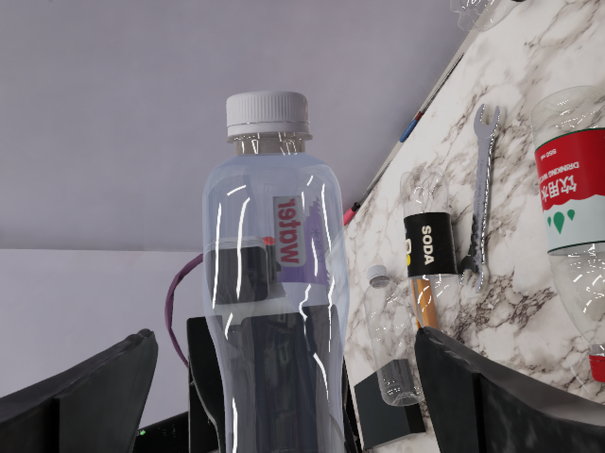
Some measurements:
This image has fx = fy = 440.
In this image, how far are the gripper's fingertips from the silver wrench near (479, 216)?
Around 431 millimetres.
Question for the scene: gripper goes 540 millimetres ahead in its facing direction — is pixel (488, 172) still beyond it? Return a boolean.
False
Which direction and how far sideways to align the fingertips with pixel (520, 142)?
245 millimetres to the right.
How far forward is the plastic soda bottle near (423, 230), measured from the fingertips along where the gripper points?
Around 317 millimetres.
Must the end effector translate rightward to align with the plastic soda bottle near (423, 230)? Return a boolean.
True
